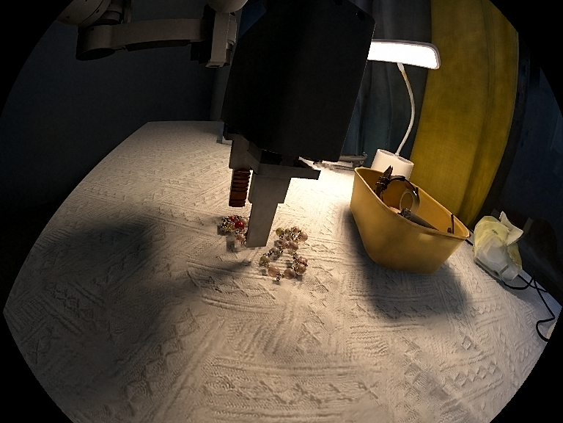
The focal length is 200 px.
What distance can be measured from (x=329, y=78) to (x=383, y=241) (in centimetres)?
14.1

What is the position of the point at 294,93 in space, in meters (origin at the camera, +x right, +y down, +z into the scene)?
(0.005, -0.047, 0.072)

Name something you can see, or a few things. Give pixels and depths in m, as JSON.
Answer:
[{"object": "yellow-green tissue pack", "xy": [497, 259], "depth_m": 0.162}, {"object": "brown strap wristwatch", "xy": [413, 205], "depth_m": 0.227}, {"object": "white desk lamp", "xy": [402, 52], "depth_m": 0.207}]

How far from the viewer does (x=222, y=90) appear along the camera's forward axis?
152.1cm

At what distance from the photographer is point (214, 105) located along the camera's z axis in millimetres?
1722

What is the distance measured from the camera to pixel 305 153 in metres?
0.089

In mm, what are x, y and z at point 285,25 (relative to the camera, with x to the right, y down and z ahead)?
(2, -79, 62)

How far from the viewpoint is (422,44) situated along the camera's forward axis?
16.7 cm

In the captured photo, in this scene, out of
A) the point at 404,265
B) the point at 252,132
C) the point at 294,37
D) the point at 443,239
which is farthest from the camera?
the point at 404,265

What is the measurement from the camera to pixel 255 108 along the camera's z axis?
0.293ft

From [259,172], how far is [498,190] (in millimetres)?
560

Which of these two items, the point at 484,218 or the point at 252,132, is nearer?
the point at 252,132

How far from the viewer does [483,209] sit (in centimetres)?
32.8

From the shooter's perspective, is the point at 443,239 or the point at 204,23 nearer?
the point at 443,239

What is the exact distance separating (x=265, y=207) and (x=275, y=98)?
0.074 meters

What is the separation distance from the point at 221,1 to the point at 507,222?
56.3 centimetres

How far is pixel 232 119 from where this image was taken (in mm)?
130

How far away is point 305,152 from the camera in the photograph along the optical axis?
0.088 metres
